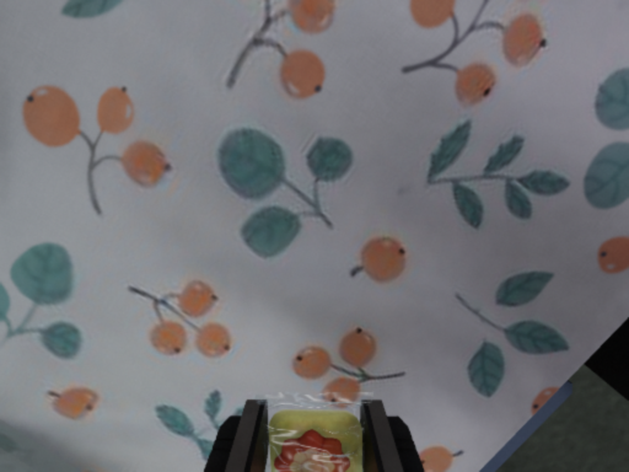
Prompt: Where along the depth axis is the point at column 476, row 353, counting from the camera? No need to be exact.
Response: Somewhere near 0.23 metres.

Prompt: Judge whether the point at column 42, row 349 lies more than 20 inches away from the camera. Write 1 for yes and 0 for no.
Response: 0

